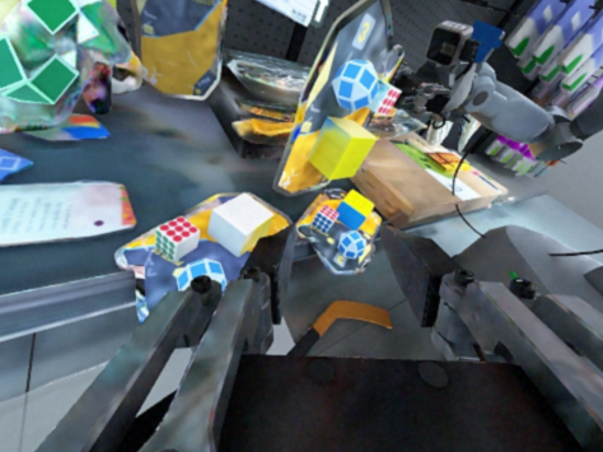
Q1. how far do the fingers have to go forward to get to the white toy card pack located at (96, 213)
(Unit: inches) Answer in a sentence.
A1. It's 3.9in.

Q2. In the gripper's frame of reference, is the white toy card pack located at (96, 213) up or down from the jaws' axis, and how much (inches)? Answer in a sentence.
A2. It's 1.1in down in the gripper's frame.

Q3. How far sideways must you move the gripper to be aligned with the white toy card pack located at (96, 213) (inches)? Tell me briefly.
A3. About 9.4in left, I think.

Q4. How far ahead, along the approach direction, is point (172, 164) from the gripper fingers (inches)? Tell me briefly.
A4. 9.8in or so.

